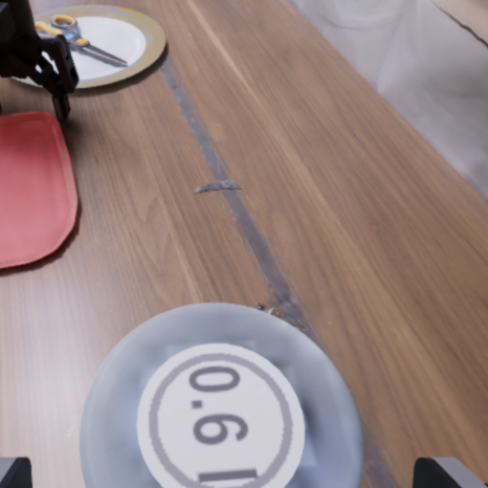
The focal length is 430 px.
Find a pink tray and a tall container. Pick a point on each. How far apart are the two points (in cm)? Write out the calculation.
Pink tray: at (18, 203), depth ≈ 47.9 cm
Tall container: at (246, 483), depth ≈ 9.5 cm
Difference across the image ≈ 23.0 cm
Depth difference = 47.9 - 9.5 = 38.4 cm
Straight-line distance = sqrt(difference across the image^2 + depth difference^2) = sqrt(23.0^2 + 38.4^2) = 44.8 cm
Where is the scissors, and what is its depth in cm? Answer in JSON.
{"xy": [76, 43], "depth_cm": 66.5}
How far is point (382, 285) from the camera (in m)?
0.41
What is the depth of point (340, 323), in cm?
38.8
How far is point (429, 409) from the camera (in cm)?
34.1
